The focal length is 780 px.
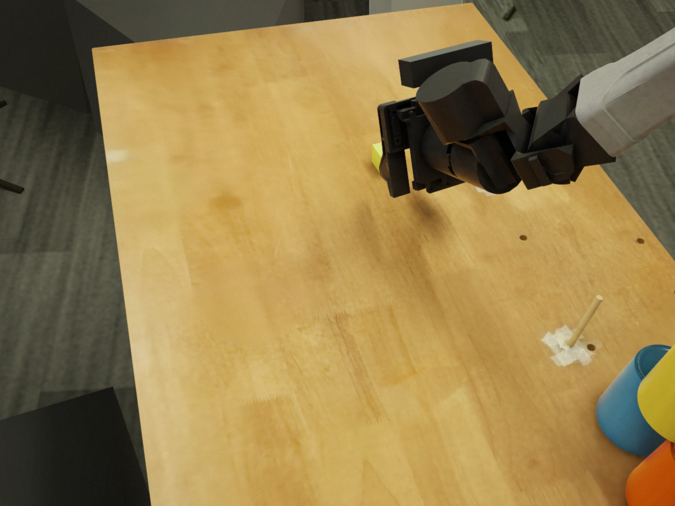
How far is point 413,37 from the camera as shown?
117.9 centimetres

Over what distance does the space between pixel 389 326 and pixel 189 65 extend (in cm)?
53.6

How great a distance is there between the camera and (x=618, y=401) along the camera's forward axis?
69.3cm

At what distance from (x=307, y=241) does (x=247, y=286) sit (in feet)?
0.306

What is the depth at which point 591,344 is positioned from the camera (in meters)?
0.791

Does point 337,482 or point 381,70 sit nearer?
point 337,482

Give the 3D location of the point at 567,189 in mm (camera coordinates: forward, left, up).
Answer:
(951, -280, 78)

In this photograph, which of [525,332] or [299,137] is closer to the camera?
[525,332]

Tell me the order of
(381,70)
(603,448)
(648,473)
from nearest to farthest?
(648,473), (603,448), (381,70)

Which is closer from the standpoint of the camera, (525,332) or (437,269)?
(525,332)

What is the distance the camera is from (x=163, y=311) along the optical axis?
80.8 centimetres

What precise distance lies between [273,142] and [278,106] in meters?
0.078

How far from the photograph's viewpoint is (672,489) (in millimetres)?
619

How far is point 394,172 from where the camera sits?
82.3cm

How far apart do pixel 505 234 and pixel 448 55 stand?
24.2 centimetres

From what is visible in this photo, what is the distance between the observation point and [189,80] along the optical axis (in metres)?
1.090

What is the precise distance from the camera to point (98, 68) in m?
1.106

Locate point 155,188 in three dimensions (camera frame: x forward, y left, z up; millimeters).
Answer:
(936, 219, 77)

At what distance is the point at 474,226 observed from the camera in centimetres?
90.3

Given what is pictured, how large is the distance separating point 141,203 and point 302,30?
42.6cm

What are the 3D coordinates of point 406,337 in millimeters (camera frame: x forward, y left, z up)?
(791, -70, -86)

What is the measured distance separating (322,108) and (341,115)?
0.031 meters

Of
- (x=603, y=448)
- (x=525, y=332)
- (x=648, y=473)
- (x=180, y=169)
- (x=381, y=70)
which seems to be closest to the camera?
(x=648, y=473)
